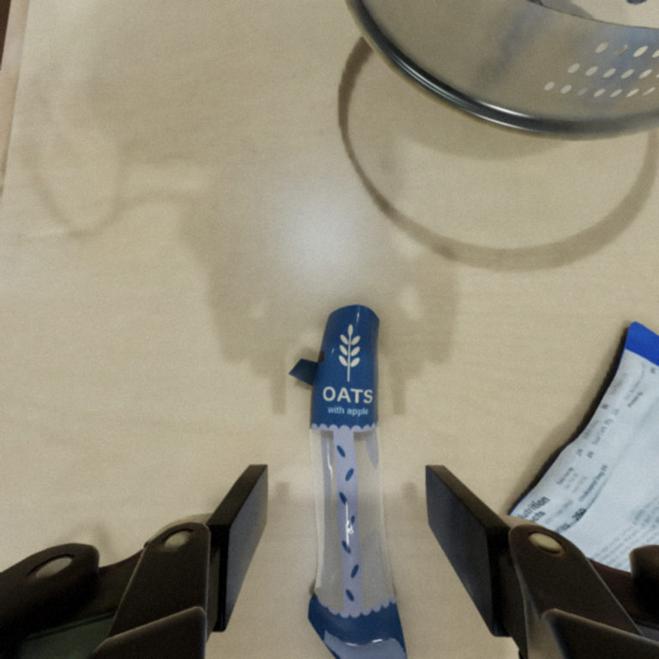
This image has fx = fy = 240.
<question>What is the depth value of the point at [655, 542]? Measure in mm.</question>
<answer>109 mm</answer>
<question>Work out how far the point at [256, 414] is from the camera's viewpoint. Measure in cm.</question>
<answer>13.8 cm</answer>
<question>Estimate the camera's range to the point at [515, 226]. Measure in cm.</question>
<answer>15.3 cm</answer>
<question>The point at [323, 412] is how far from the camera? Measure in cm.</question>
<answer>12.5 cm</answer>
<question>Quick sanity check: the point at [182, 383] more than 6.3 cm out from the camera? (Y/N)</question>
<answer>Y</answer>
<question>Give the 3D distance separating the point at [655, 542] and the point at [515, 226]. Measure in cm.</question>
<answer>16.9 cm</answer>
